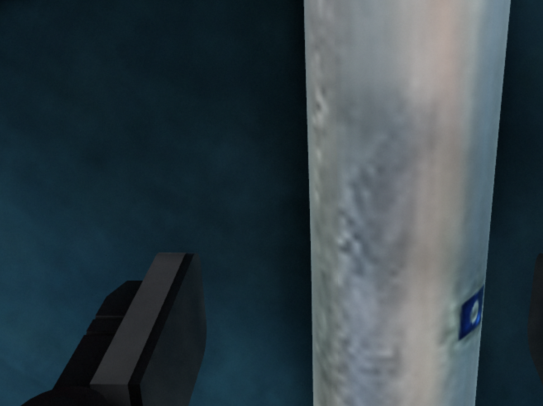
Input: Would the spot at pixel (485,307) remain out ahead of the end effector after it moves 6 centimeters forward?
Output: No
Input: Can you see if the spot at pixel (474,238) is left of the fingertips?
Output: No
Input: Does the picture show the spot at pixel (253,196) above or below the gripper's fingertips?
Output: Above
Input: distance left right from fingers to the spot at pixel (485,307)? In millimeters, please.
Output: Right: 31 millimeters
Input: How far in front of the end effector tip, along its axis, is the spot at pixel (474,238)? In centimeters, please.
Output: 0.7 centimeters
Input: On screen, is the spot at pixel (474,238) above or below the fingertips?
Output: Above
